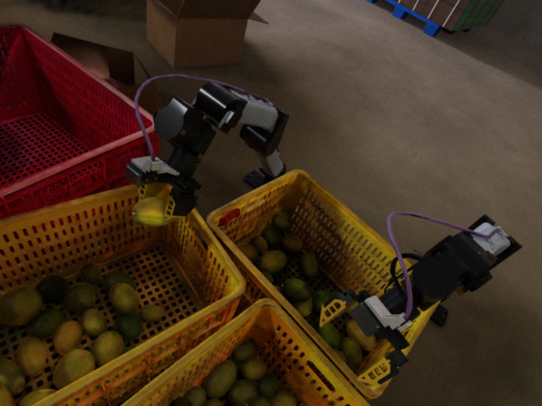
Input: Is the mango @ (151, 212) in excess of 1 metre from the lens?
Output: no
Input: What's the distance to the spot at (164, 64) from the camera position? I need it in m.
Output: Estimated at 1.64 metres.
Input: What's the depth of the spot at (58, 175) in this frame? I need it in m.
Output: That's 0.68 metres.
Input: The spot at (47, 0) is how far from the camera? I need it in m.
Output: The spot at (47, 0) sits about 1.75 metres away.
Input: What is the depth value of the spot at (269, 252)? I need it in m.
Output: I'd estimate 0.96 metres.
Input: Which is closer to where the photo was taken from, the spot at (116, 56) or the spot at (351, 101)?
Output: It's the spot at (116, 56).
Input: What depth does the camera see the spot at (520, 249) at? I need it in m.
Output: Somewhere near 1.40 metres.
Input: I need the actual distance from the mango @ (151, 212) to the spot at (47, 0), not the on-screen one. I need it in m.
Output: approx 1.85 metres
